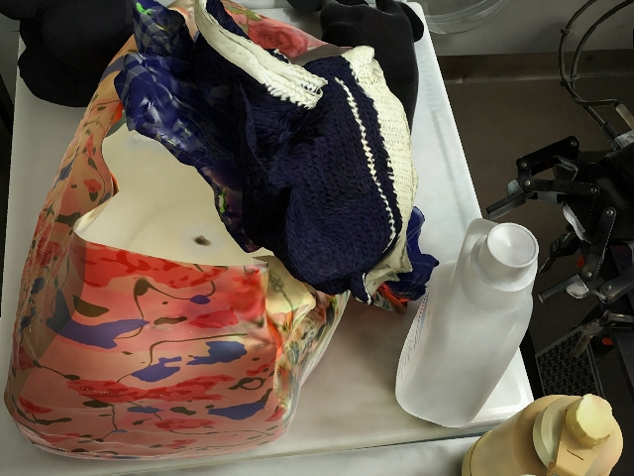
Tell me the distance from the camera to the white laundry detergent bottle at (454, 356).
=> 70.9 centimetres
Estimate how far from the lens the surface at (551, 450) is.
=> 62.6 centimetres
Does the surface at (514, 30) appear deeper in the image than the surface at (568, 282)? Answer yes or no.
=> yes
What is the distance between the camera and the surface at (136, 116)?
=> 72.6 centimetres
which of the surface at (273, 131) and the surface at (116, 147) does the camera see from farther away
=> the surface at (116, 147)
What distance separates the surface at (400, 200) from the camera?
=> 83.3 centimetres
Roughly how far is the surface at (514, 30) from the surface at (116, 147) in the actual scene?
=> 192.7 centimetres
